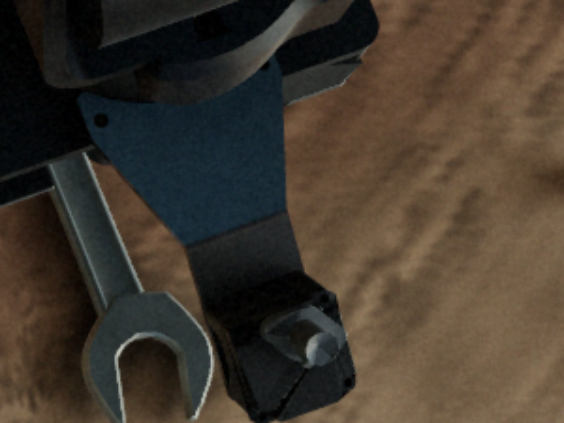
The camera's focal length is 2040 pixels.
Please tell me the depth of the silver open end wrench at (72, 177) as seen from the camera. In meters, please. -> I'd say 0.612 metres.
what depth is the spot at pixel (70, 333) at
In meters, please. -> Somewhere near 0.609 metres.
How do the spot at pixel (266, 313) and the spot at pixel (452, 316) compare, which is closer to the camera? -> The spot at pixel (266, 313) is in front.
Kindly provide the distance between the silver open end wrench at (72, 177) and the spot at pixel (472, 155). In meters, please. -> They're about 0.137 metres apart.
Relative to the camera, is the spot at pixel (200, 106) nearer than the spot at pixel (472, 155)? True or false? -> true
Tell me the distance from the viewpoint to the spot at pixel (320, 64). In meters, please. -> The spot at pixel (320, 64) sits about 0.478 metres away.
